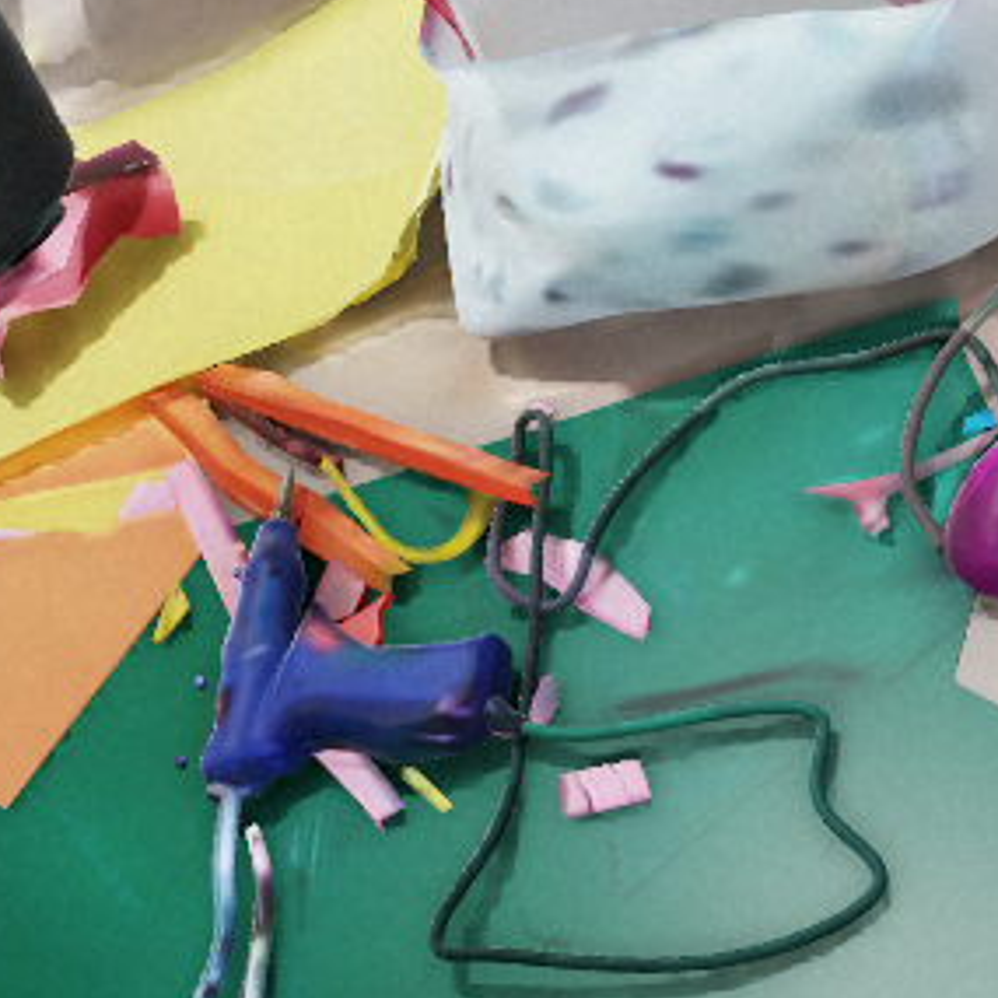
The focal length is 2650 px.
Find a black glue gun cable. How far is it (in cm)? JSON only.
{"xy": [435, 947], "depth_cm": 86.8}
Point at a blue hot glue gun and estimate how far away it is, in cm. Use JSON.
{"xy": [253, 744], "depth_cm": 95.5}
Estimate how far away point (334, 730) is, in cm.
94.3
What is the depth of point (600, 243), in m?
0.984
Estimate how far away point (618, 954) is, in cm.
85.4
